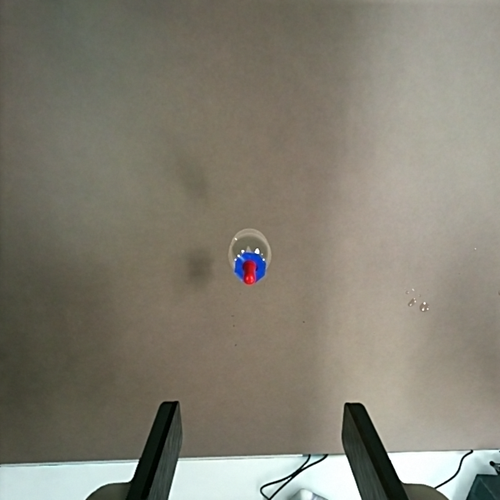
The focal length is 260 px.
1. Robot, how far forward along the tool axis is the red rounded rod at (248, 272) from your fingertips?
Approximately 6.2 in.
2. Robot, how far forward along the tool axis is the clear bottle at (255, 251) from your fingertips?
Approximately 8.7 in.
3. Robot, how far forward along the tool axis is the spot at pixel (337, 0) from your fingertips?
Approximately 11.7 in.
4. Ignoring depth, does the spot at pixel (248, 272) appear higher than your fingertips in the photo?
Yes.
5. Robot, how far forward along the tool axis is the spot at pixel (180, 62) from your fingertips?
Approximately 11.6 in.
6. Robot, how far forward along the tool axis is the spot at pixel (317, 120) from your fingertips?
Approximately 11.7 in.
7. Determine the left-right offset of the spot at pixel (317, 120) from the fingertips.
Should be 3.4 in right.
